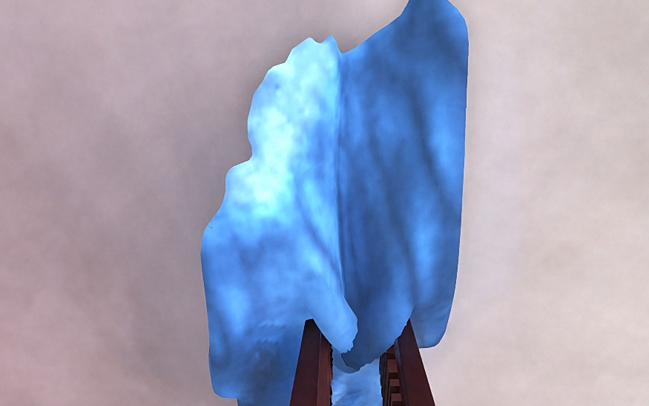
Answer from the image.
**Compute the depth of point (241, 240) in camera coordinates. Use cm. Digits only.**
10.4

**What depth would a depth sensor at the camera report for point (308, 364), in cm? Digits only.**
10.4

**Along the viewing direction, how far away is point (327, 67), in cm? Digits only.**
10.4

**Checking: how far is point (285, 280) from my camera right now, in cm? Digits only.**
11.0

